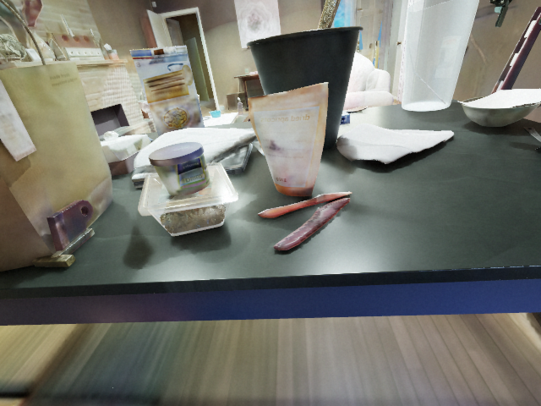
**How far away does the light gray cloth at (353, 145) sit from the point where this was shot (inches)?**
25.8 inches

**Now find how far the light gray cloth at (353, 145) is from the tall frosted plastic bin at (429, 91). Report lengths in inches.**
18.7 inches

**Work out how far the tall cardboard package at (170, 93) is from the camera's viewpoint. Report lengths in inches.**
36.2 inches

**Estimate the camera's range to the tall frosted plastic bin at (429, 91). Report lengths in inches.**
34.9 inches

